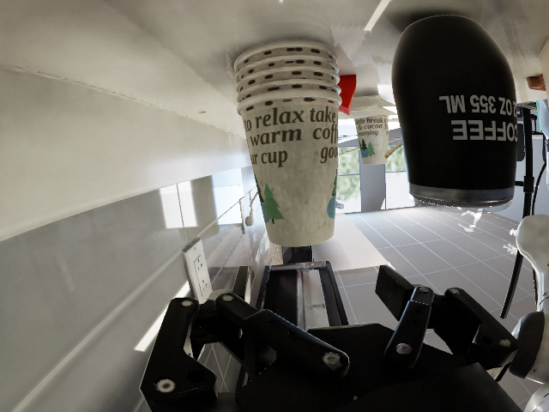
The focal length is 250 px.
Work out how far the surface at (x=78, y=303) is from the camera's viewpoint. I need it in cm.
That's 14.9 centimeters.

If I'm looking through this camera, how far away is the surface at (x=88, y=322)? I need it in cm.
Looks like 15.5 centimeters.

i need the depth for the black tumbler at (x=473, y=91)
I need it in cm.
Somewhere near 9.0 centimeters.

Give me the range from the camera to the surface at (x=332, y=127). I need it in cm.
18.0 centimeters from the camera.

